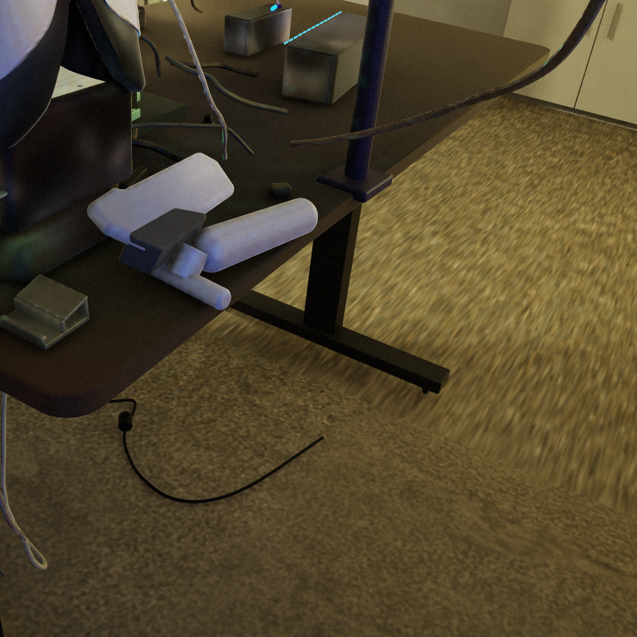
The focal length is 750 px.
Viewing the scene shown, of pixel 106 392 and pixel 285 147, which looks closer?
pixel 106 392

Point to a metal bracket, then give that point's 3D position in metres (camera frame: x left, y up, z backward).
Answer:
[68,311], at (0.161, 0.005, -0.482)

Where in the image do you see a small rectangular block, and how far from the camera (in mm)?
[259, 22], 1054 mm

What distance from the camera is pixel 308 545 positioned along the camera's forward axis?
1.287 meters

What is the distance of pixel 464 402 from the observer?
65.09 inches

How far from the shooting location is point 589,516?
1.415m

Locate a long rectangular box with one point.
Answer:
(331,65)

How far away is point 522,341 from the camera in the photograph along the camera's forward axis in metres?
1.879

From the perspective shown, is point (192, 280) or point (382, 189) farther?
point (382, 189)

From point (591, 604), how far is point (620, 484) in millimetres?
318

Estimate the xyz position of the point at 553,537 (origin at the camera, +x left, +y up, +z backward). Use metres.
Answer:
(-0.426, -0.397, -1.363)

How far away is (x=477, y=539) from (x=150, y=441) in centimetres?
63.5

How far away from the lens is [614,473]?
1520 mm

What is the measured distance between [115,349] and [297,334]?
1.245 metres

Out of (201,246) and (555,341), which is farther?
(555,341)

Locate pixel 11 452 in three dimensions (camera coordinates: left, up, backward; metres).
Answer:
(0.566, -0.247, -1.385)

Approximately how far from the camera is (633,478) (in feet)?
4.967

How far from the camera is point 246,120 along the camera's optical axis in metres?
0.853

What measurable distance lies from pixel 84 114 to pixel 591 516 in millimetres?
1226

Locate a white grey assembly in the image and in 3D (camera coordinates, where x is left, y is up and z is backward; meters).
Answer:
(142, 208), at (0.123, 0.077, -0.525)

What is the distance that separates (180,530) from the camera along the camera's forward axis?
128.2 cm
